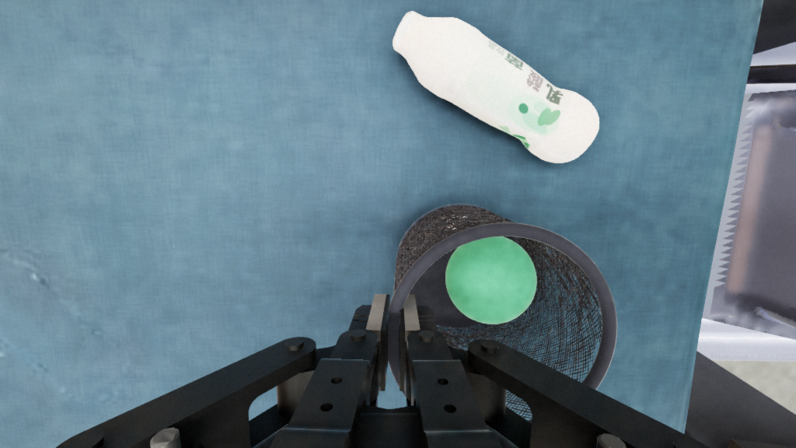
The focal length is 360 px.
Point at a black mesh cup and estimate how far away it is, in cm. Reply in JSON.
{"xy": [424, 250], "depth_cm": 14.8}
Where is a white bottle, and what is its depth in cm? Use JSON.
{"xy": [514, 88], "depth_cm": 18.1}
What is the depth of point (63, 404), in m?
0.258
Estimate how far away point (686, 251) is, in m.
0.233
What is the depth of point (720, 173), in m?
0.224
